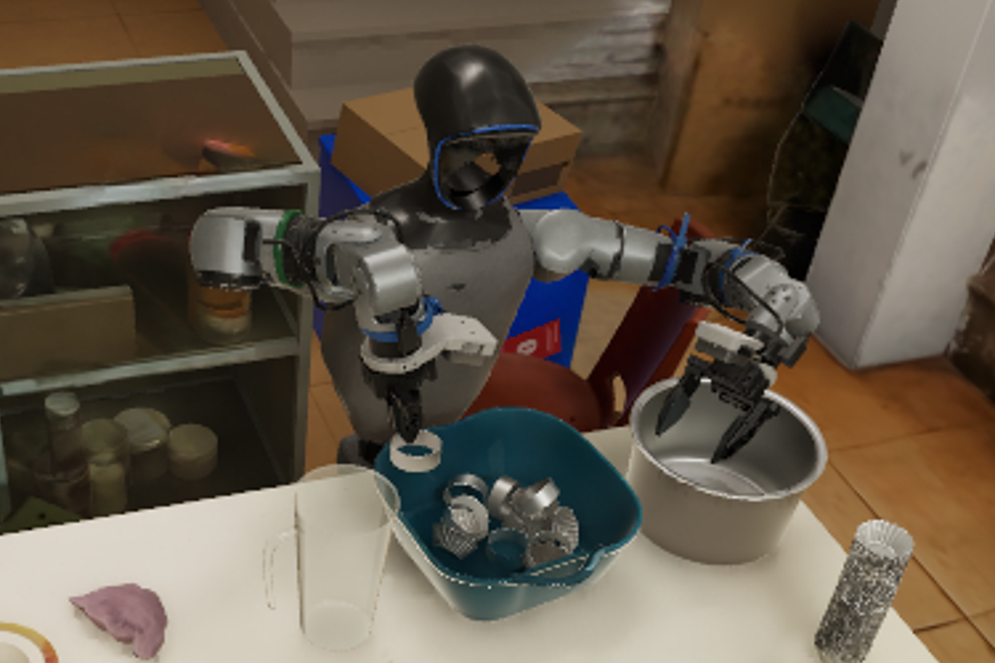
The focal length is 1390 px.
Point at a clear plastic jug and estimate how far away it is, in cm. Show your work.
Pixel: (330, 494)
Opposite edges: (306, 638), (346, 464)
Span in pixels = √((346 − 306)² + (638 − 464)²) = 179 px
Real span ≈ 18.6 cm
Depth = focal length × real span / span in pixels = 1390 × 18.6 / 179 = 144.4 cm
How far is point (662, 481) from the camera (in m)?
1.491
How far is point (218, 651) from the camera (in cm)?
139.0
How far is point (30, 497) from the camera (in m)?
2.259
